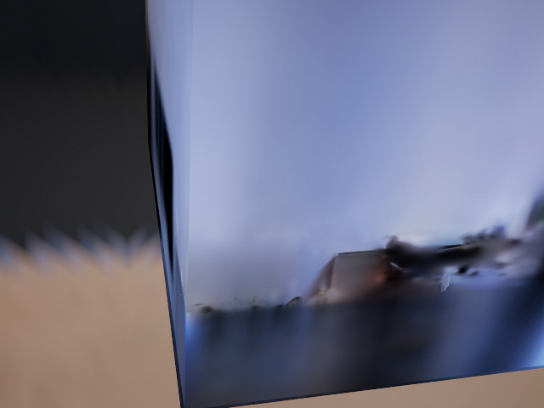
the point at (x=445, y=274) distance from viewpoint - 11.0 feet.
